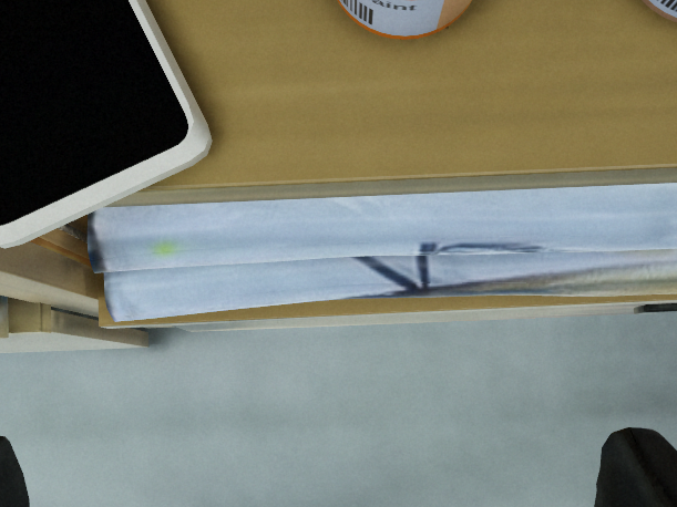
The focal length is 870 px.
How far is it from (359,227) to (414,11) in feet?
1.006

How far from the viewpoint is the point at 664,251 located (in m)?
0.588

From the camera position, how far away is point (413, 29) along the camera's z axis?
27.0 centimetres

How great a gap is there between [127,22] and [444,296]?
1.275ft

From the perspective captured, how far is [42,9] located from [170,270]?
0.341 meters

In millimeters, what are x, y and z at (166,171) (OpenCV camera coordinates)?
(-53, -25, 268)

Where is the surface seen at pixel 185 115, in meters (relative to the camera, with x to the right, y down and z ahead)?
(-0.046, -0.041, 0.265)

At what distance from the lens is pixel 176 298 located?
1.971 ft

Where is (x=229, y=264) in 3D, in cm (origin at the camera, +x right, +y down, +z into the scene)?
(-7.3, 0.7, 58.1)

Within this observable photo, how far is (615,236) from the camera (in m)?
0.556

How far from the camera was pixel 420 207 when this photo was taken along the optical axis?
556 mm

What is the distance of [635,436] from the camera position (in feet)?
0.313

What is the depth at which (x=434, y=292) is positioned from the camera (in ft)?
2.005

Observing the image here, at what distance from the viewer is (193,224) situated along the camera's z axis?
1.825ft

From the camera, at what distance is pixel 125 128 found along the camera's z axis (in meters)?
0.265

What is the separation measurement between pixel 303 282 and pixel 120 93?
1.130 ft

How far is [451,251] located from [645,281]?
0.137m
